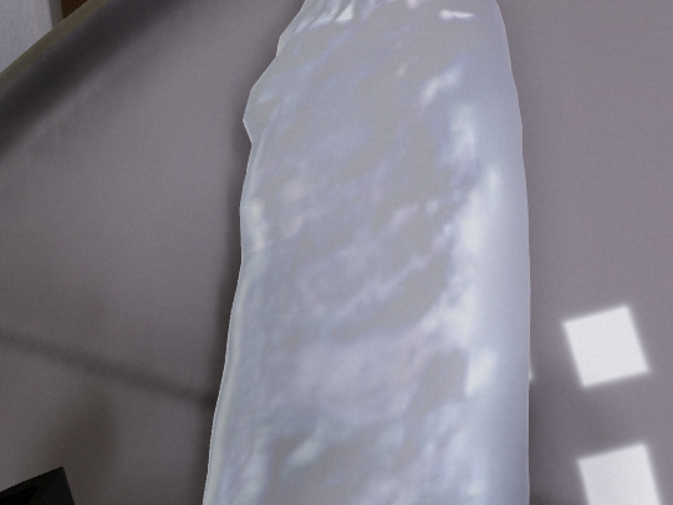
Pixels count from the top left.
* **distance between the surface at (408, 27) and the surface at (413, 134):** 0.025 meters
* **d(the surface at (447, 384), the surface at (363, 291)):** 0.026 meters
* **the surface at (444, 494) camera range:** 0.121 meters
